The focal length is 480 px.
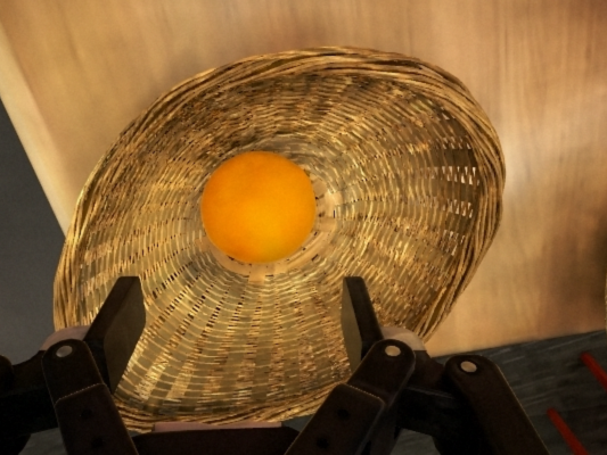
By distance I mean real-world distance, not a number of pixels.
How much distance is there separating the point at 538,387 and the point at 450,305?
1.724 m

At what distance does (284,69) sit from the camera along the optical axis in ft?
0.606

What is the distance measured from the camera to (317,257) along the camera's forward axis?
283mm

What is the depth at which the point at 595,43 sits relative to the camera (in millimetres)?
244

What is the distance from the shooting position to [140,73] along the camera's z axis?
241 mm

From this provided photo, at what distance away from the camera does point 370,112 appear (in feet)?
0.718

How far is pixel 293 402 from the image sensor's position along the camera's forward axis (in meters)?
0.258

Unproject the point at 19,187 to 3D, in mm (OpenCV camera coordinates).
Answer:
(-799, -114, 1304)

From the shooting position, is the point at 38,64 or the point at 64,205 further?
the point at 64,205

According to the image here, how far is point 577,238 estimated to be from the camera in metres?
0.293

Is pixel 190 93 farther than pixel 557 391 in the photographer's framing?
No

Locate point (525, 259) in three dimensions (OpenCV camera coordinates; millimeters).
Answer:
(136, 20, 299)

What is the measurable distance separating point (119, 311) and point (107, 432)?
55 mm

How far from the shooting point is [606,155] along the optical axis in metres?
0.271

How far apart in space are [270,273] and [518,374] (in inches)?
64.58

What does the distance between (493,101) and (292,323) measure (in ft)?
0.551

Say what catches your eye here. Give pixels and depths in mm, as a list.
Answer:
- brown basket (490, 170): 189 mm
- orange fruit (261, 226): 214 mm

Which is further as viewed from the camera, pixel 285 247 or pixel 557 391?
pixel 557 391
